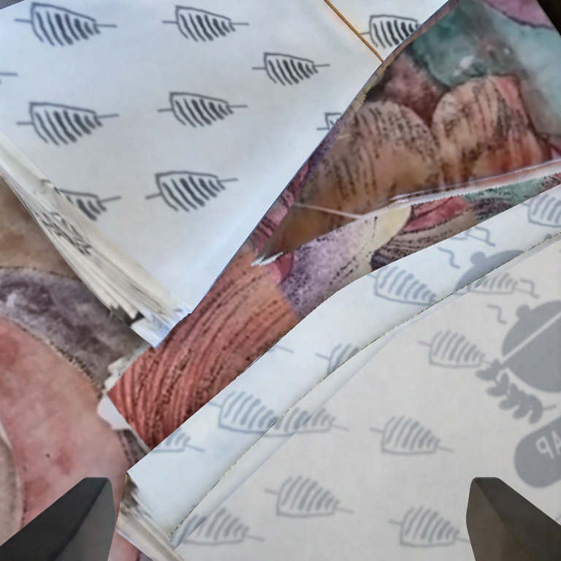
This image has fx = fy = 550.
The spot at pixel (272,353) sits 204 mm from the camera.
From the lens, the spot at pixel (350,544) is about 197 mm away.
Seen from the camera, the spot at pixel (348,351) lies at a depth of 209 mm.
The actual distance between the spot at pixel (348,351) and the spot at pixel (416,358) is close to 26 mm.
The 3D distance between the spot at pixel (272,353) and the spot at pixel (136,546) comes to 86 mm.
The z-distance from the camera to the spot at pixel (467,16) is 253 mm.
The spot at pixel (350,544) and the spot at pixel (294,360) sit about 69 mm from each other.
